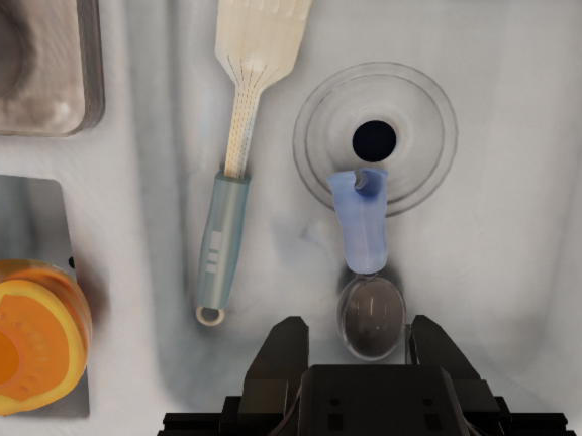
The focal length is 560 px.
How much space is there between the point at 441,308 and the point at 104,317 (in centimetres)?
14.7

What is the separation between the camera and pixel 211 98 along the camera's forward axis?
23.2 cm

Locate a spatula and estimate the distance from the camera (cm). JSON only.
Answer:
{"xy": [277, 28], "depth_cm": 21.8}

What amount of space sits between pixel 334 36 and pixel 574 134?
106 mm

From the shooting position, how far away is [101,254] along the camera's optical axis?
192 mm

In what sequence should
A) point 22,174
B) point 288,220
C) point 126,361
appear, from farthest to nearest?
point 288,220, point 126,361, point 22,174

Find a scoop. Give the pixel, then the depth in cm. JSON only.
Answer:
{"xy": [365, 310], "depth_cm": 25.6}

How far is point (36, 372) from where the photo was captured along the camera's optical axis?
0.585ft

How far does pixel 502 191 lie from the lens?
0.783ft

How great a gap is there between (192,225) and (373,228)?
0.081 meters

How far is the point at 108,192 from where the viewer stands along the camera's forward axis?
185 mm

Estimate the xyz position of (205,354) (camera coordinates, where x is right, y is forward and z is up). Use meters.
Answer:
(-0.037, 0.249, -0.060)

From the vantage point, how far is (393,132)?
0.255 m

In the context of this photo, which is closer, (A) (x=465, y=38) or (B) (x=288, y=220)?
(A) (x=465, y=38)

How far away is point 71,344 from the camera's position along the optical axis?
174 mm

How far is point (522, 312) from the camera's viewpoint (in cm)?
25.7

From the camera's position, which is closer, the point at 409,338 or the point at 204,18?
the point at 409,338

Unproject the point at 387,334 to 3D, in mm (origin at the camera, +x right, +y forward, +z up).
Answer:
(44, 251, -53)

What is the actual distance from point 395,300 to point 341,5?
12.6cm
